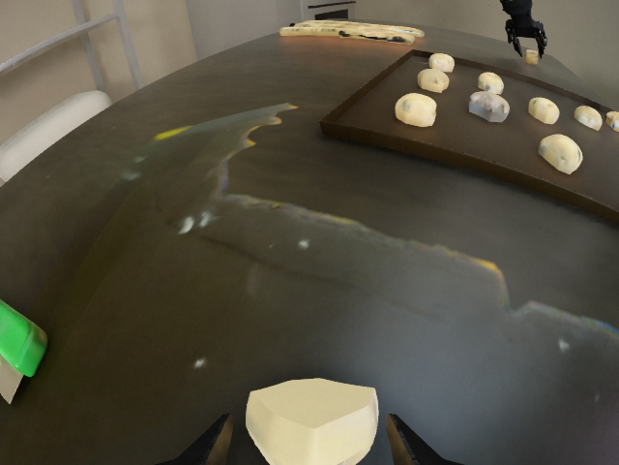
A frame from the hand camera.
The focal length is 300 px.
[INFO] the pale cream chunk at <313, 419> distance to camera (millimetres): 68
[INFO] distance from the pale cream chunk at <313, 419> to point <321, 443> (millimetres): 7
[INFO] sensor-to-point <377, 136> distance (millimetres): 232
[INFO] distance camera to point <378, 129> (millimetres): 259
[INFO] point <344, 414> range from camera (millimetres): 72
